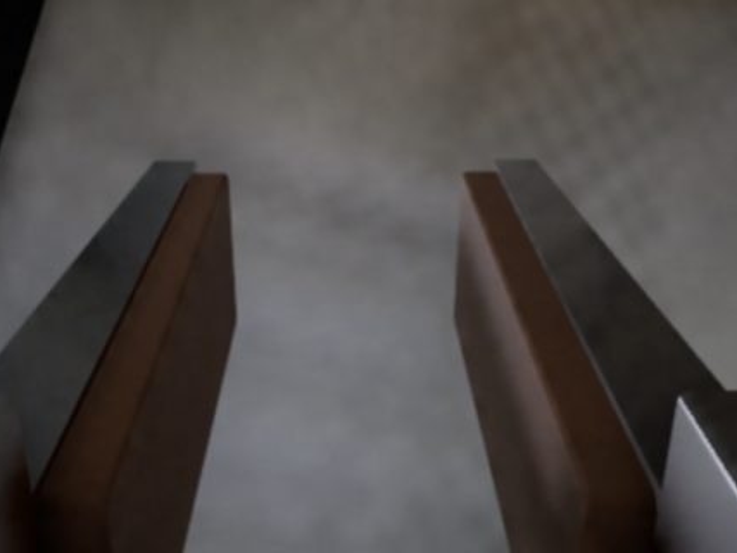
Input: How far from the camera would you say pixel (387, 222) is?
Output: 7.1 in.
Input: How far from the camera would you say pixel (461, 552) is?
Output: 7.0 in.
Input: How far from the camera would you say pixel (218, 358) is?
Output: 2.9 in.
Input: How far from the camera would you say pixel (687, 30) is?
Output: 8.9 in.
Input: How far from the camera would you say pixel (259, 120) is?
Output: 6.8 in.
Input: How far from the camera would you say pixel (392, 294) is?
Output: 7.1 in.
